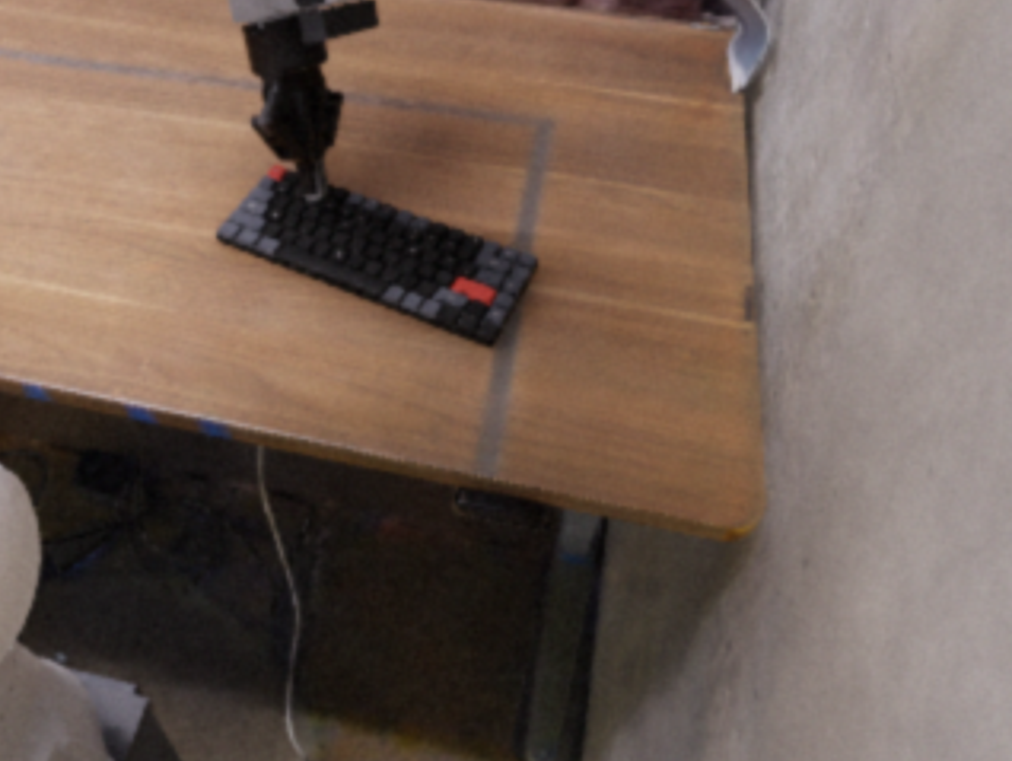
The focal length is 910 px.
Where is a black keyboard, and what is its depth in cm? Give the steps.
Position in the image: (319, 240)
Endpoints: (245, 197), (518, 304)
Size in pixels = √((518 - 245)² + (304 - 197)²) = 293 px
Physical size ≈ 30.4 cm
Distance = focal length · physical size / size in pixels = 910 · 30.4 / 293 = 94.4 cm
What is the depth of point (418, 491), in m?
1.721
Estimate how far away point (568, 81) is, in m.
1.111
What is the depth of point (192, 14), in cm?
121.3
